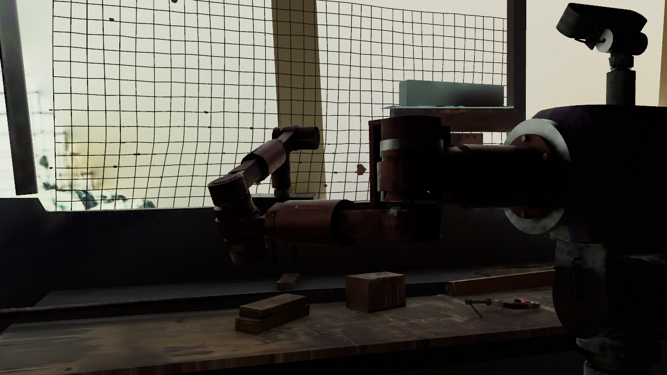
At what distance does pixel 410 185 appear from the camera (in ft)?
2.603

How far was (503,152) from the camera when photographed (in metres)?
0.854

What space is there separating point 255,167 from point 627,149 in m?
0.638

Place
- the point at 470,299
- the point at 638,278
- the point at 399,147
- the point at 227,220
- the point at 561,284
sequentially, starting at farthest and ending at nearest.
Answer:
the point at 470,299
the point at 227,220
the point at 561,284
the point at 638,278
the point at 399,147

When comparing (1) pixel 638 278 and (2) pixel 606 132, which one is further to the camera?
(1) pixel 638 278

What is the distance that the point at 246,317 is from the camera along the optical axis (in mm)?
1115

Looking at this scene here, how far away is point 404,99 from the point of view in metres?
1.764

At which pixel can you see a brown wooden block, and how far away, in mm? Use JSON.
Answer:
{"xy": [372, 286], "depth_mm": 1258}

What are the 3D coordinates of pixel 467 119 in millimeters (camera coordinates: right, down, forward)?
(402, -204, 1794)

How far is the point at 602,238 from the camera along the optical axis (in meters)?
0.886

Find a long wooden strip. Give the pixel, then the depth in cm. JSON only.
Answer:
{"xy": [464, 286], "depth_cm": 143.3}

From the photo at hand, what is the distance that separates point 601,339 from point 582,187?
27.2 centimetres

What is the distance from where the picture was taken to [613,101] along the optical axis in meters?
0.953

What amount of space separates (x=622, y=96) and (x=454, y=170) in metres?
0.339

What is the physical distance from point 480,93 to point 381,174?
1.111m

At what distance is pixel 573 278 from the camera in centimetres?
94.0

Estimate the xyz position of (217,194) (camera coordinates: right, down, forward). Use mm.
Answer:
(-201, 11, 1038)

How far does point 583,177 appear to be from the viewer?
0.874 meters

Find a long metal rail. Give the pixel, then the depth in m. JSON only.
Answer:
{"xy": [203, 301], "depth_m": 1.270}

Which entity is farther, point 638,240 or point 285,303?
point 285,303

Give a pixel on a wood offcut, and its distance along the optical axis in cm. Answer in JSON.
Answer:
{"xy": [290, 315], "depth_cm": 117.6}
